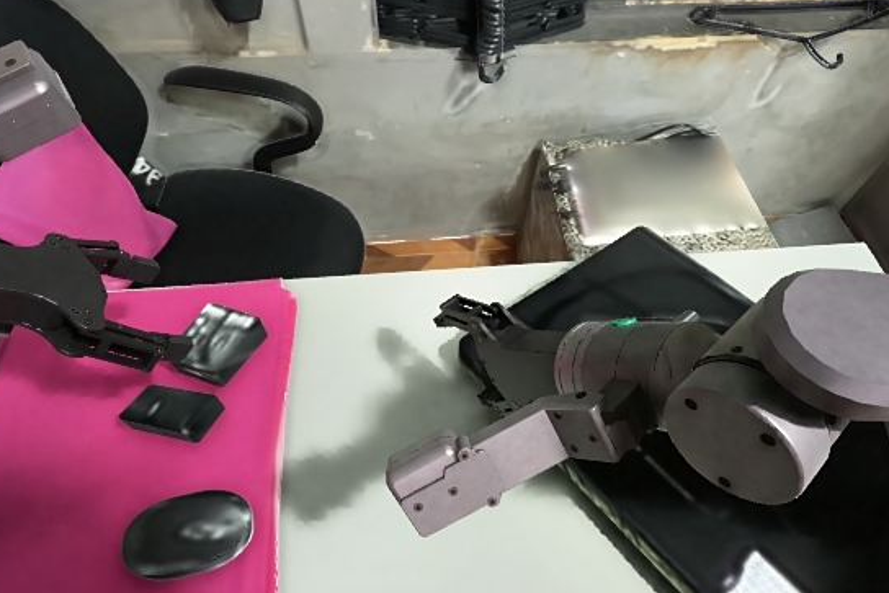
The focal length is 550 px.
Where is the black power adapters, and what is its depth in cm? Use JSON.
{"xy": [214, 335], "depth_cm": 49.1}
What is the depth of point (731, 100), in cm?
120.5
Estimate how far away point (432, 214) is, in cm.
144.6
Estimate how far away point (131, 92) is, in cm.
98.7
